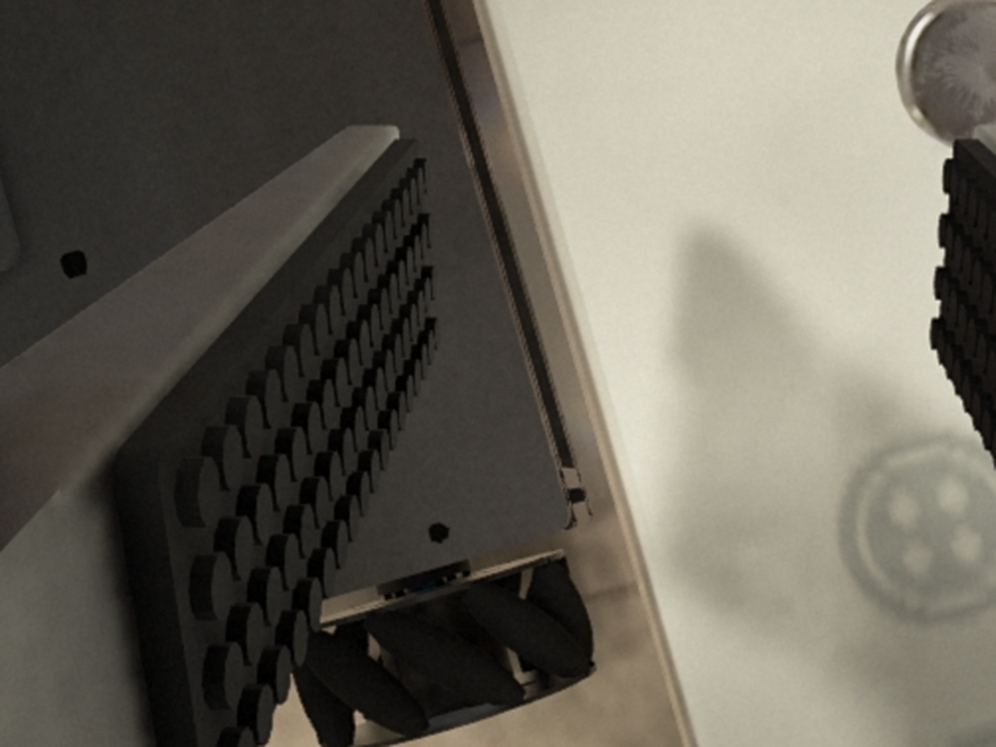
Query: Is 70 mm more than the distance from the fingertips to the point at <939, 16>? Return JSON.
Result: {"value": false}
